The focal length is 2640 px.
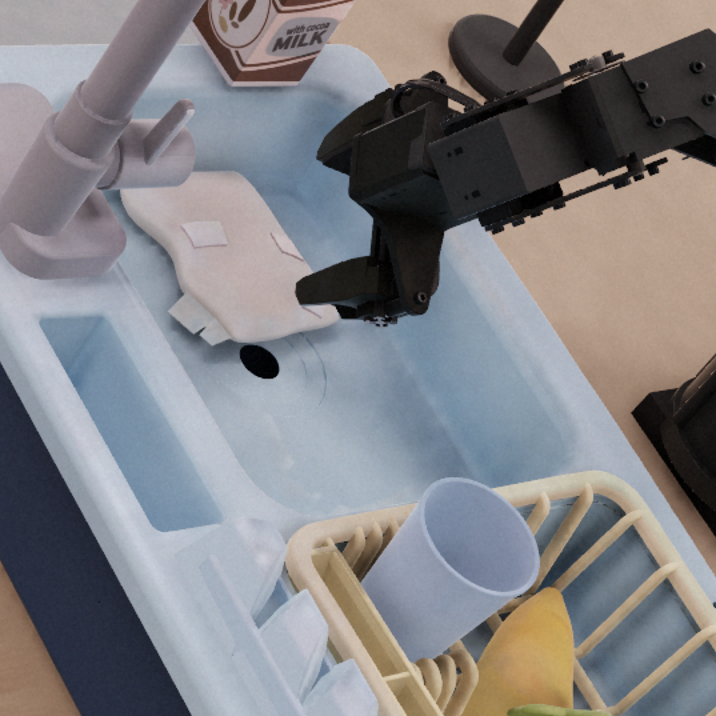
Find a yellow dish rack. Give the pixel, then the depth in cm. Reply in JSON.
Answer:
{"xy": [407, 712], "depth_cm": 91.6}

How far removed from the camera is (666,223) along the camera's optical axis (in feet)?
4.665

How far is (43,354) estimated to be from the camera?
3.033 ft

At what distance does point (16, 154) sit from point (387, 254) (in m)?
0.154

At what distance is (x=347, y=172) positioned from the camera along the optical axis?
1080mm

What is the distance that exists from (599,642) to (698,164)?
0.498 metres

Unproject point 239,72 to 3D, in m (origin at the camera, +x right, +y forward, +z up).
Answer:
(-0.049, 1.081, 0.117)

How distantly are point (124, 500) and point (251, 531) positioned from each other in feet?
0.150

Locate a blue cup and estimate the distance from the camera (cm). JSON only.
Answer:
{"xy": [423, 602], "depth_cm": 91.5}

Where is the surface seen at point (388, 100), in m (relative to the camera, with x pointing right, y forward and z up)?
(0.012, 1.038, 0.101)

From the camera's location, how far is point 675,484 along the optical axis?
50.01 inches

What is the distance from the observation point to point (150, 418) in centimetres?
94.5

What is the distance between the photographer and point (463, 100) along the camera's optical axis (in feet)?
3.188

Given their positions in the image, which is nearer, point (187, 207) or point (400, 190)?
point (400, 190)

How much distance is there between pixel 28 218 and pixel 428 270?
16.5 centimetres

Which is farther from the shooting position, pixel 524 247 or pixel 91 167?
pixel 524 247

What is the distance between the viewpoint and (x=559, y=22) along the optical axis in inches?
59.21

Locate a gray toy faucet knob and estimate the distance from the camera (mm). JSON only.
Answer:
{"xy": [167, 140], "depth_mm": 936}

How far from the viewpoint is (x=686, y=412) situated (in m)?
1.258
